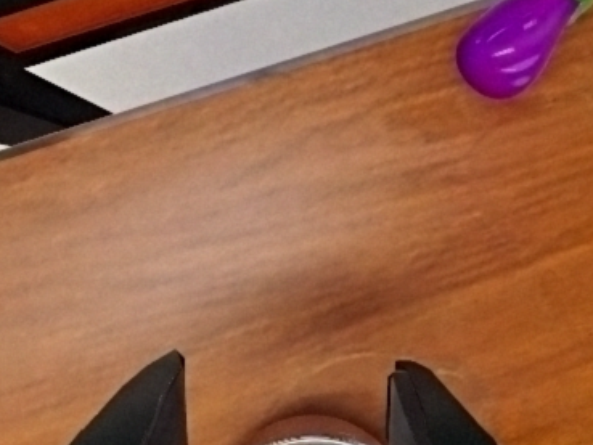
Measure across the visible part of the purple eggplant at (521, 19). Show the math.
Actual span ≈ 3.3 cm
Opposite edges: (502, 0), (552, 50)
Span in pixels = sqrt((552 - 502)^2 + (50 - 0)^2) = 71 px
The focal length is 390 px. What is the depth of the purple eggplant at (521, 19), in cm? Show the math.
Distance from the camera = focal length * actual span / span in pixels = 390 * 3.3 / 71 = 18.1 cm
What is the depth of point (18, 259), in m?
0.181
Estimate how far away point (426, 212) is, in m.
0.185
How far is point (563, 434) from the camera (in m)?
0.180
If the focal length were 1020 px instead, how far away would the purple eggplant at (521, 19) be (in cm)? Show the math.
Distance from the camera = focal length * actual span / span in pixels = 1020 * 3.3 / 71 = 47.4 cm
